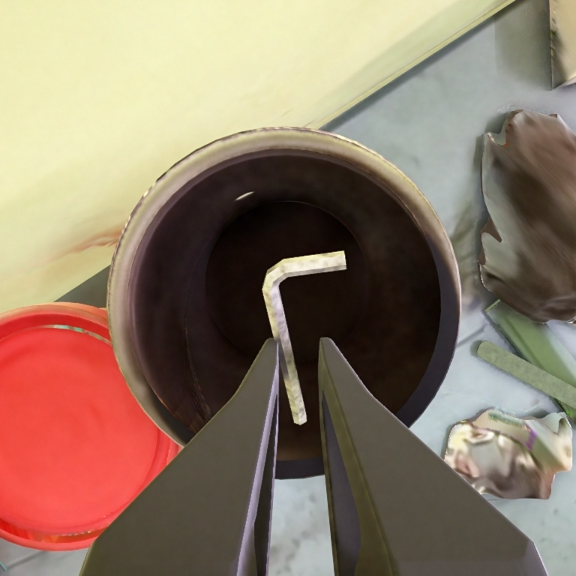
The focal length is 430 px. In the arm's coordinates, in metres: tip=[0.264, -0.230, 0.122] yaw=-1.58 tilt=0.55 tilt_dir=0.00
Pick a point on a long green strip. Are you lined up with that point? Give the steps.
Long green strip: at (553, 390)
Spot straight below the gripper: (293, 300)
Offset right in the image ≈ 0.174 m
Offset up in the image ≈ -0.061 m
Image right, in the arm's axes = (cos(yaw), sin(yaw)) = (cos(-1.58), sin(-1.58)) = (-0.009, -1.000)
Image up, in the arm's axes = (-sin(yaw), cos(yaw)) = (1.000, -0.009)
Move = offset right × image right + offset up × image up = 0.174 × (-0.009, -1.000) + (-0.061) × (1.000, -0.009) = (-0.063, -0.173) m
Goal = tip + move = (0.264, -0.230) + (-0.063, -0.173) = (0.201, -0.403) m
Distance to move = √((-0.063)² + (-0.173)²) = 0.184 m
Lined up (within 0.02 m)? 0.184 ≥ 0.02, so no
